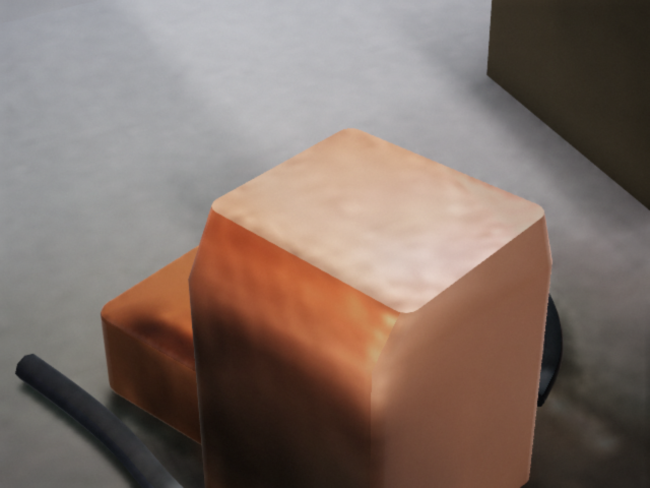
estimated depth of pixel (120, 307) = 23.5 in
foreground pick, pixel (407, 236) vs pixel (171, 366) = Pixel (407, 236)
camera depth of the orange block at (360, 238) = 18.8 in
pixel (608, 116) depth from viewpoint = 28.4 in
